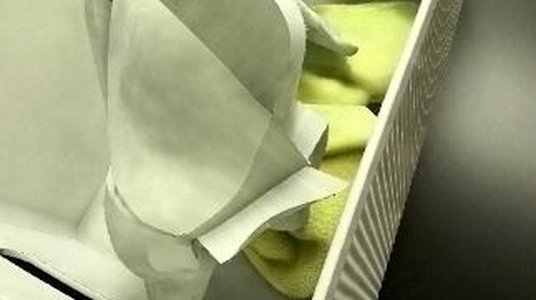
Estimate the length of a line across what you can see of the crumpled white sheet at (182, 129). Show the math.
True span ≈ 11.2 cm
Opposite edges: (107, 137), (321, 116)
Span in the image = sqrt((321 - 107)^2 + (137 - 116)^2) = 215 px
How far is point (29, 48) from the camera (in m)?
0.30
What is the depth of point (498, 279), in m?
0.25
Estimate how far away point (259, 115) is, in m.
0.17
